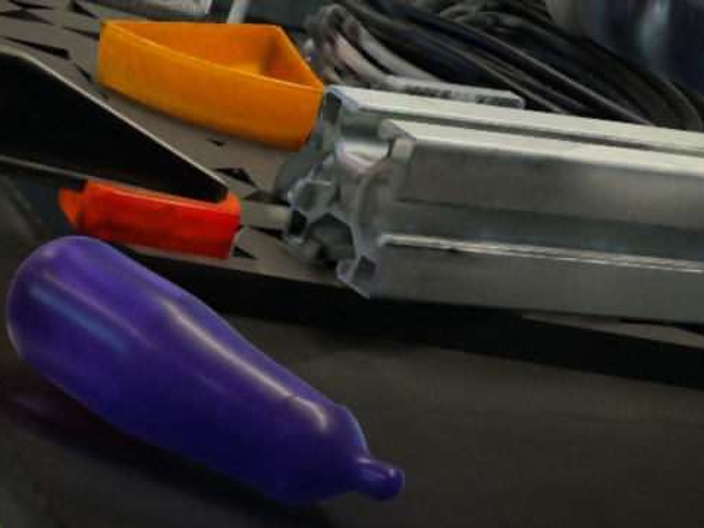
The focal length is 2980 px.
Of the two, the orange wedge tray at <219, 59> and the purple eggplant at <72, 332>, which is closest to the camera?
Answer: purple eggplant
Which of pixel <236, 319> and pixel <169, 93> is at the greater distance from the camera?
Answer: pixel <169, 93>
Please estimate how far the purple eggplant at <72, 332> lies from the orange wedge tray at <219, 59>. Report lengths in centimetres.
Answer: 29.1
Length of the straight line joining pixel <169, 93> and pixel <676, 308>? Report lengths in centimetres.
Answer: 15.5
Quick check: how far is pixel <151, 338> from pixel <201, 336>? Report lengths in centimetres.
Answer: 0.9
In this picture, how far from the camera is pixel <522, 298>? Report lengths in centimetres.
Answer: 70.2
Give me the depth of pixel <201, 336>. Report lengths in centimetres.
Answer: 55.7
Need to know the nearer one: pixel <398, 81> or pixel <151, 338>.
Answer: pixel <151, 338>
